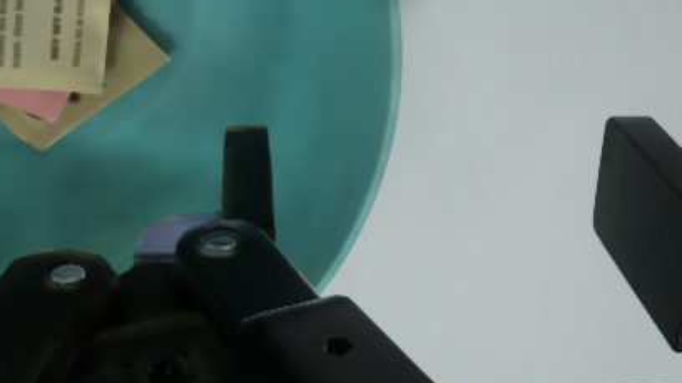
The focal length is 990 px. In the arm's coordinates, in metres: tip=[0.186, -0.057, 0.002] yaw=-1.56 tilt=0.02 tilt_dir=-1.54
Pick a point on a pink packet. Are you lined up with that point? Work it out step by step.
Pink packet: pixel (15, 97)
Spot straight below the gripper: (352, 1)
Error right in the image ≈ -0.087 m
Error up in the image ≈ -0.016 m
Image right, in the arm's axes = (cos(yaw), sin(yaw)) = (cos(-1.56), sin(-1.56)) = (0.011, -1.000)
Image up, in the arm's axes = (-sin(yaw), cos(yaw)) = (1.000, 0.011)
Move = error right * image right + error up * image up = -0.087 * (0.011, -1.000) + (-0.016) * (1.000, 0.011) = (-0.017, 0.087) m
Goal = tip + move = (0.186, -0.057) + (-0.017, 0.087) = (0.169, 0.030) m
Length of the move = sqrt((-0.017)^2 + 0.087^2) = 0.089 m
Lined up (within 0.02 m)? 0.089 >= 0.02, so no
